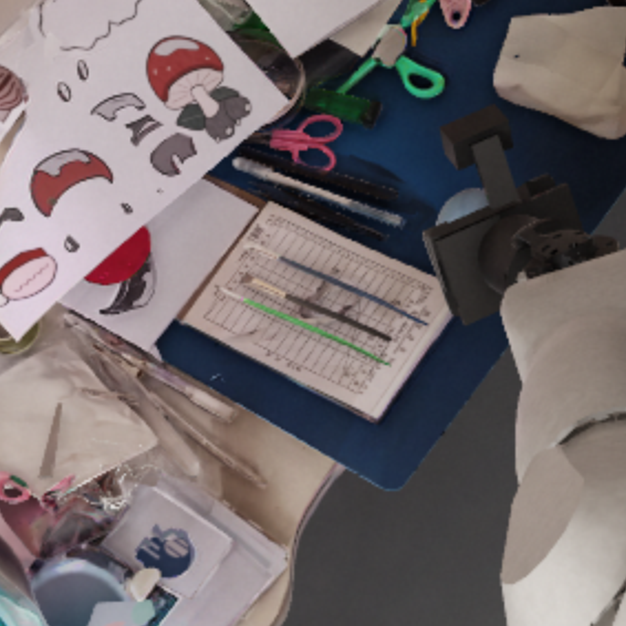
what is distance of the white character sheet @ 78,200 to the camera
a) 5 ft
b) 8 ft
a
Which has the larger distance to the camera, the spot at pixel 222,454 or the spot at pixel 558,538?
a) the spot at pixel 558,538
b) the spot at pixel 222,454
b
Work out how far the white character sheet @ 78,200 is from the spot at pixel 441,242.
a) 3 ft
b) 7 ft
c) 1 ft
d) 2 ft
c
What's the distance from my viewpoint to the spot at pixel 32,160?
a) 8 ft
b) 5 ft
b
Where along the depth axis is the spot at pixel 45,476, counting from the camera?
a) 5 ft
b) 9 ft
a
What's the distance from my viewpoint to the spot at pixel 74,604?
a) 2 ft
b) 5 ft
b
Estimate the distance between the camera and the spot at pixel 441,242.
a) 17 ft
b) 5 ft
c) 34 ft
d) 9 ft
b
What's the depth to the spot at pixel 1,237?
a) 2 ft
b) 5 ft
b
